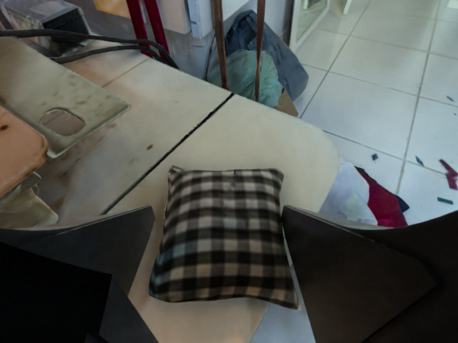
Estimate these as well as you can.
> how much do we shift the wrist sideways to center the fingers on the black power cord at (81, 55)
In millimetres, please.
Left: 164 mm
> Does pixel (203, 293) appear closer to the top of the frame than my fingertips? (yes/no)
No
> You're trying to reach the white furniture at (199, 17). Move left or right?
Left
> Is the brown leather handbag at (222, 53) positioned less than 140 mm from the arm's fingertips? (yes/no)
No
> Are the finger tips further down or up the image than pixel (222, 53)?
Down
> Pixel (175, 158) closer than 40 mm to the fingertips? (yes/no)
No
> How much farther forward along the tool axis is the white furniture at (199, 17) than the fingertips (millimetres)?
280 mm
